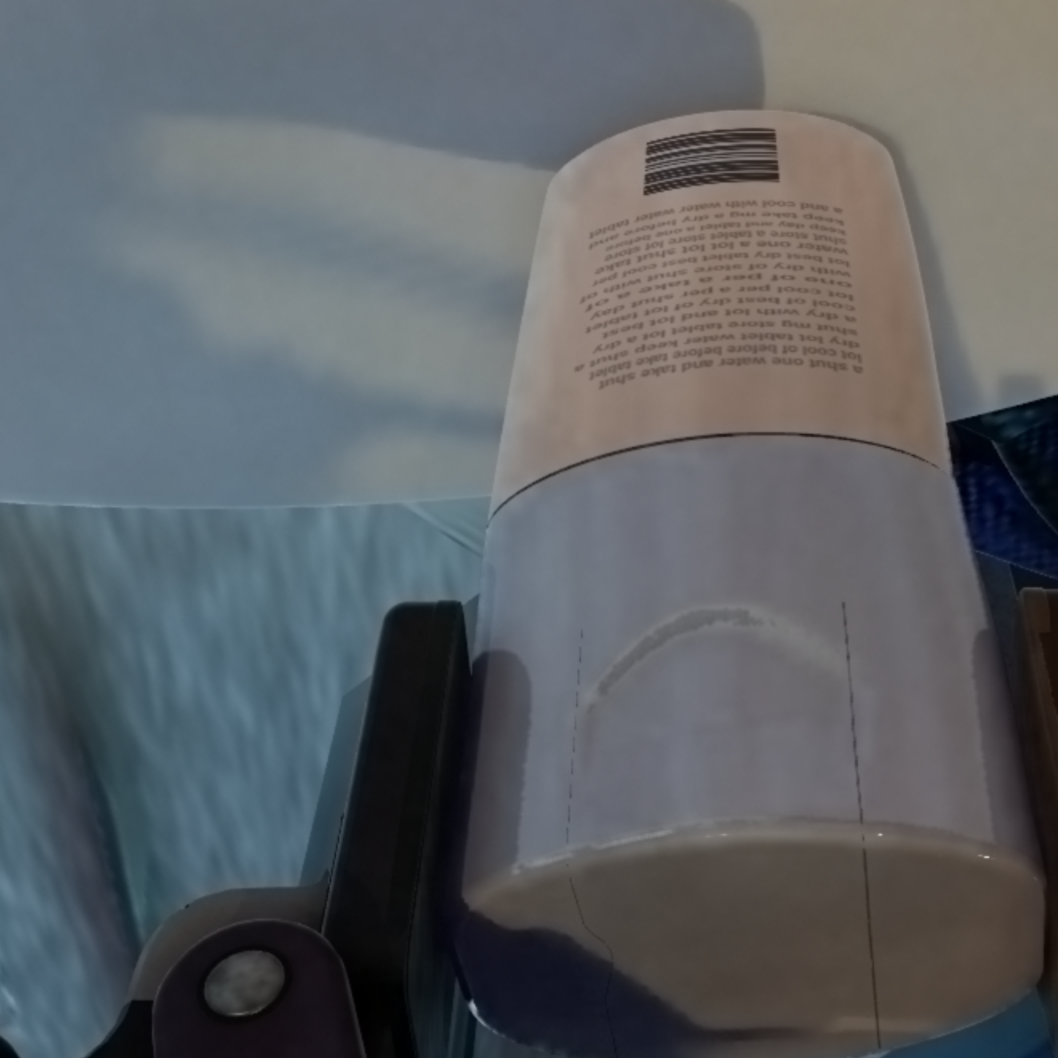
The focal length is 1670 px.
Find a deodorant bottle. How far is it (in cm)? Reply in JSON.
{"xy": [748, 311], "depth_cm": 17.3}
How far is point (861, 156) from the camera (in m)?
0.209
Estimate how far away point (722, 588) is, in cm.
13.9
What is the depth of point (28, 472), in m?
0.289
